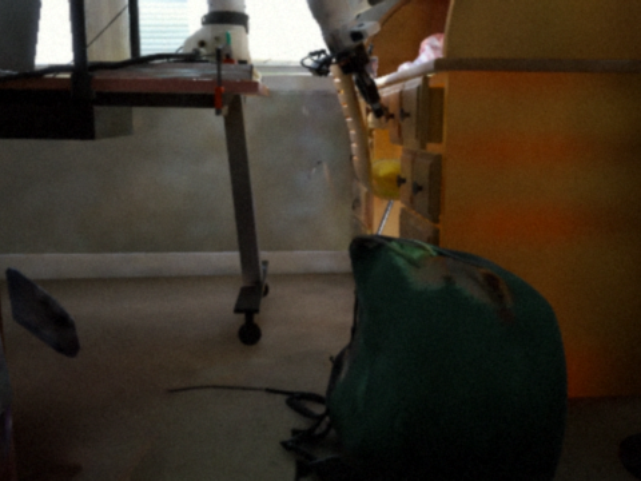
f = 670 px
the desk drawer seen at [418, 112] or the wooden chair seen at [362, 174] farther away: the wooden chair
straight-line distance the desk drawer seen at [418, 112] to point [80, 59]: 85.5cm
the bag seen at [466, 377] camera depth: 99.2cm
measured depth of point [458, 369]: 99.5cm
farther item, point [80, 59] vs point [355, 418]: point [80, 59]
